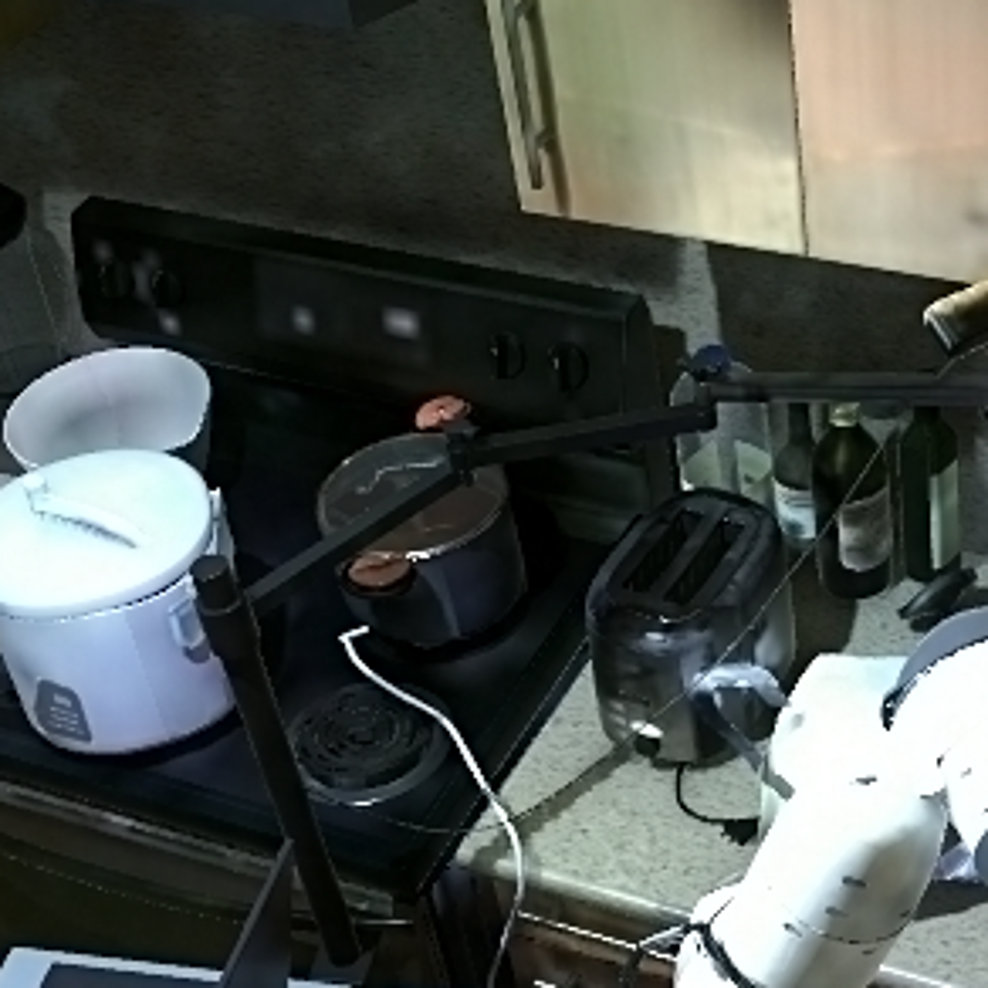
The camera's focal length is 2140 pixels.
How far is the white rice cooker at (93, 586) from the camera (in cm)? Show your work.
Actual span ≈ 32.3 cm
Edges: (68, 457), (127, 754)
Apparent span = sqrt((127 - 68)^2 + (754 - 457)^2) = 303 px
Depth = focal length * actual span / apparent span = 2140 * 32.3 / 303 = 228.1 cm
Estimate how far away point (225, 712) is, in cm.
231.1
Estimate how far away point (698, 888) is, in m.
2.171
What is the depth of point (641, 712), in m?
2.247
